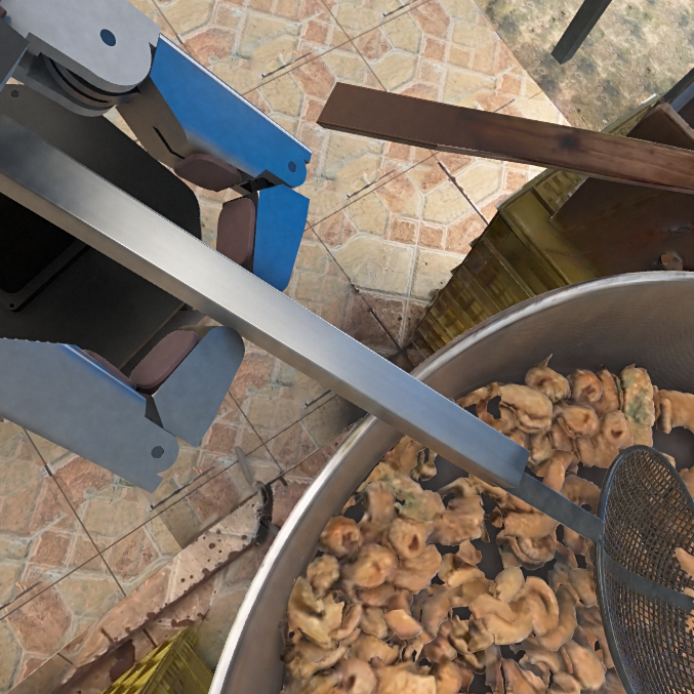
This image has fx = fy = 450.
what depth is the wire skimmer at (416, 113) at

approximately 37.7 centimeters

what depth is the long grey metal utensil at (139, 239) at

approximately 19.2 centimeters

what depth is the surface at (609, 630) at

approximately 23.3 centimeters

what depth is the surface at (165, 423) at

approximately 18.5 centimeters

